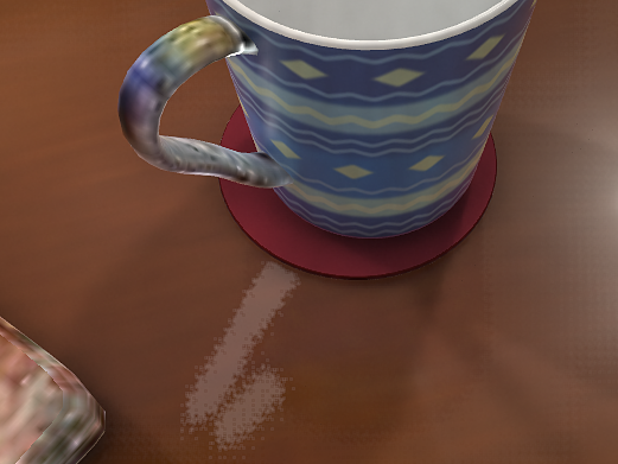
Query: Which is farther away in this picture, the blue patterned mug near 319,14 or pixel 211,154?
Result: The blue patterned mug near 319,14.
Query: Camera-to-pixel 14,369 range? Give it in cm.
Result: Approx. 38.5 cm.
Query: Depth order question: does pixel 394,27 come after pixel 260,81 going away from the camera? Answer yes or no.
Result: Yes.
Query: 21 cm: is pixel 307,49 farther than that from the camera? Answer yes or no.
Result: Yes.
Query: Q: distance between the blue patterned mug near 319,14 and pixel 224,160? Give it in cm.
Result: Approx. 8.2 cm.
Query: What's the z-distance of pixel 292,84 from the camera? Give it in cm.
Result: Approx. 35.4 cm.
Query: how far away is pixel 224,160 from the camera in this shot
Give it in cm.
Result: Approx. 37.7 cm.
